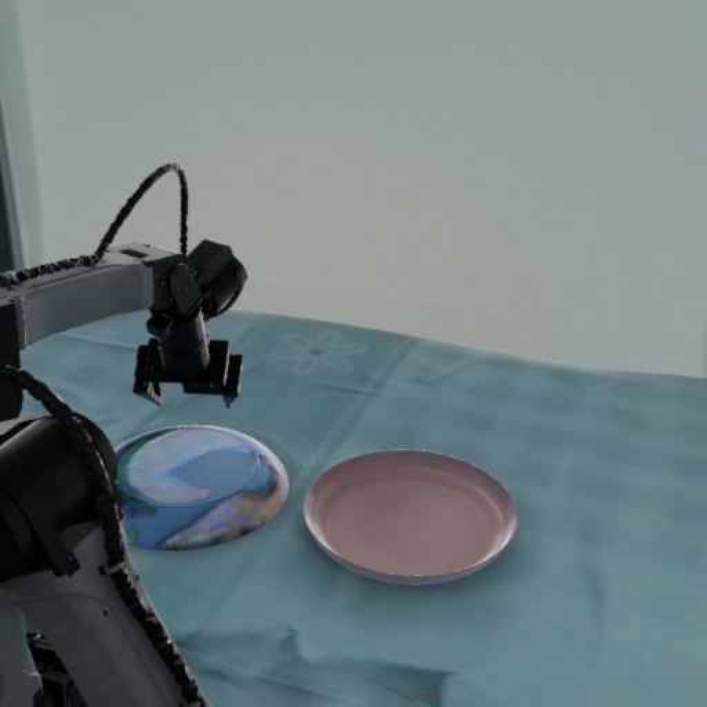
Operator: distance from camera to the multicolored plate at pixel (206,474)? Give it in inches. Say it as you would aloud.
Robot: Forty-four inches
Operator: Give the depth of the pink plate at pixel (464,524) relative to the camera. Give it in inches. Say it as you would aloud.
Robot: Forty-three inches
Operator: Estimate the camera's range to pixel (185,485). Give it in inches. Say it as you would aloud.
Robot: Forty-three inches
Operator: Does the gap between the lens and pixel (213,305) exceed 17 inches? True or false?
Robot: True
